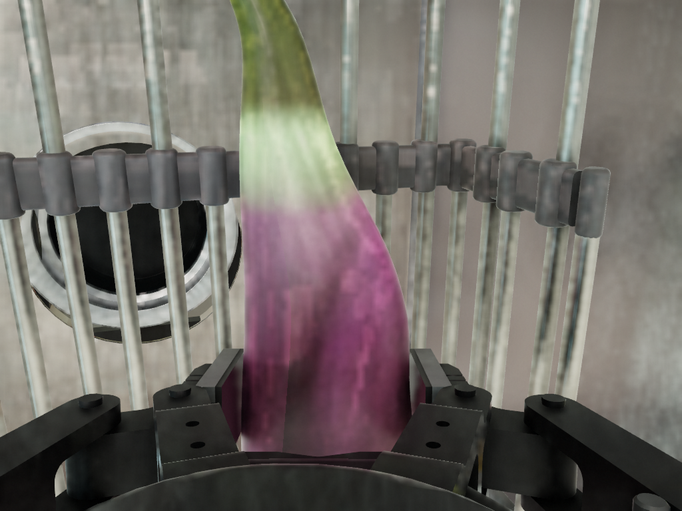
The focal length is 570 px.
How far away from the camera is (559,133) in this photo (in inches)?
5.62

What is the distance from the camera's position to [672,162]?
17.5 centimetres

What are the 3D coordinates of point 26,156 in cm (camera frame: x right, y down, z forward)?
(-14.8, -4.7, 26.6)

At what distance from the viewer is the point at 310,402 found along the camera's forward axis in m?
0.14

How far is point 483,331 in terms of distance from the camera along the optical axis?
0.19 meters

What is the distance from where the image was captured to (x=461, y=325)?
1.011 feet

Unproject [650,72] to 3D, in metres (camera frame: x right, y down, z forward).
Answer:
(0.098, -0.058, 0.179)

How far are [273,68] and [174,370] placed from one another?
0.767 feet

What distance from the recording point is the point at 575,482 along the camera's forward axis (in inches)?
4.82

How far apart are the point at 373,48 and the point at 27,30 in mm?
194

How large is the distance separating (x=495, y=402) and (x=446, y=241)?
143mm

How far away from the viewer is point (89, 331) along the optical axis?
169 mm

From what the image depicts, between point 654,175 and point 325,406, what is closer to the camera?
point 325,406

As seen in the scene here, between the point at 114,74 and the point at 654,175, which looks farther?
the point at 114,74

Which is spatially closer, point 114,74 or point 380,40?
point 114,74

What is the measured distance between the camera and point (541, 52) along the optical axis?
0.23m

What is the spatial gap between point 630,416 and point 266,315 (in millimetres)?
141
